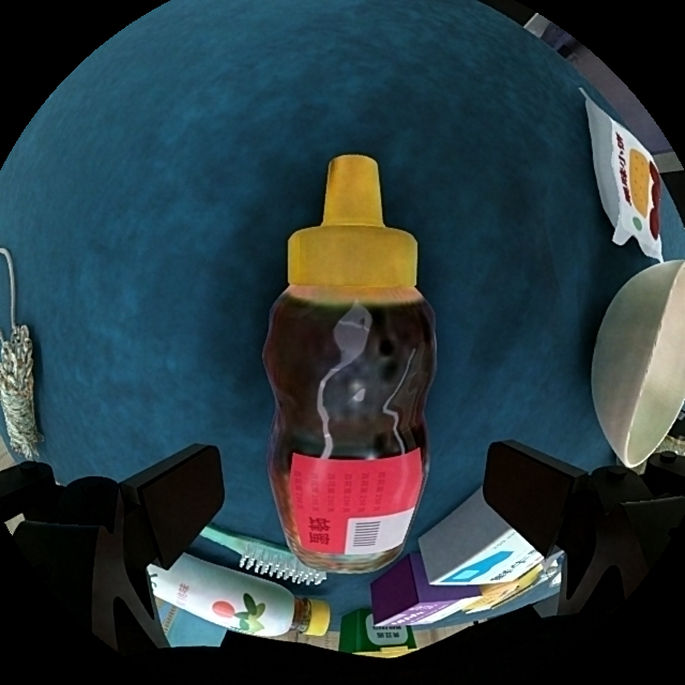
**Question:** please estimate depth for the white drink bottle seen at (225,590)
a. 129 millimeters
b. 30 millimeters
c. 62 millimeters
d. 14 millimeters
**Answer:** a

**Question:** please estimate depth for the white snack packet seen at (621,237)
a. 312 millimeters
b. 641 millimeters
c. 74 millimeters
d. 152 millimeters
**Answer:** c

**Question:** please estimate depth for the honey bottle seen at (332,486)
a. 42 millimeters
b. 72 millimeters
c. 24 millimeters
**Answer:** b

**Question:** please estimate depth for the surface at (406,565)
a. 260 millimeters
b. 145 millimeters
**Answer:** b

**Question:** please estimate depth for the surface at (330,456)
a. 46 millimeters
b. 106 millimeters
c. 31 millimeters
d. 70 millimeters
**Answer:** d

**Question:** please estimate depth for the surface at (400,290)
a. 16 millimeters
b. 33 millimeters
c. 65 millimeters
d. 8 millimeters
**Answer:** c

